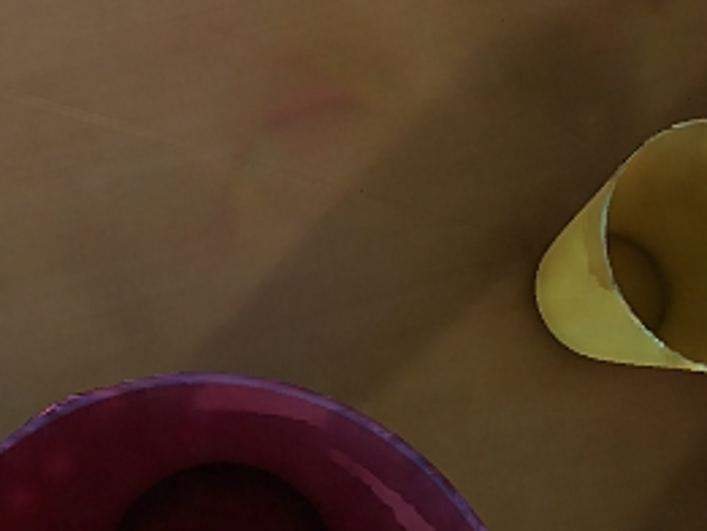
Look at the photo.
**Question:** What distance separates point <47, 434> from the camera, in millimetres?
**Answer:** around 89 mm

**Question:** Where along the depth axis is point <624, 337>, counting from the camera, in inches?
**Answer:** around 9.8 in

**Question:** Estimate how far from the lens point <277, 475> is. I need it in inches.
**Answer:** around 6.5 in

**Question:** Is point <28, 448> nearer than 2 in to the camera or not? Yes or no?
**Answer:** no

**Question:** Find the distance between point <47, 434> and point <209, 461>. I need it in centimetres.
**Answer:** around 7.7 cm

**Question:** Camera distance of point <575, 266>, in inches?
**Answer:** around 10.3 in

